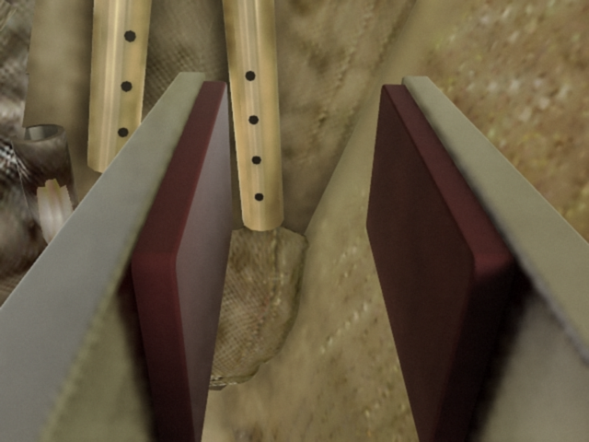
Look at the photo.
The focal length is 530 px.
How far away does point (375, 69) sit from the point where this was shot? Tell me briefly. Approximately 186 millimeters.
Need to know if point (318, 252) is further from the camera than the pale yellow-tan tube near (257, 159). yes
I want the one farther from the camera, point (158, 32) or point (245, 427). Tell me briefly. Point (245, 427), by depth.
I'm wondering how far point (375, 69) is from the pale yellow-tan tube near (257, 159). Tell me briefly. I get 53 millimeters.
